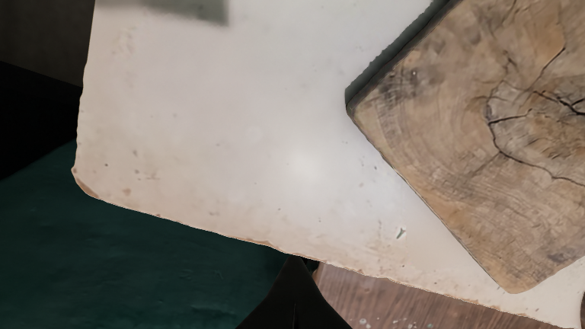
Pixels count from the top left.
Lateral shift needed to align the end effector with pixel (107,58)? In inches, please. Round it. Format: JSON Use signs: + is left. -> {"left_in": 6}
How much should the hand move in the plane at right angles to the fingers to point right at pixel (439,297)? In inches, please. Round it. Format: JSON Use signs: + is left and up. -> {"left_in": -7, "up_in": -9}
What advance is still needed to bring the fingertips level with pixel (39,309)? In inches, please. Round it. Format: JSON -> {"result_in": 7}
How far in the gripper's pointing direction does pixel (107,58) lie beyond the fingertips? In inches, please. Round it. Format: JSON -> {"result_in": 6}
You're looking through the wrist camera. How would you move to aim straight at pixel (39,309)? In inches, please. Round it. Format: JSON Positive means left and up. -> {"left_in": 12, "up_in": -9}
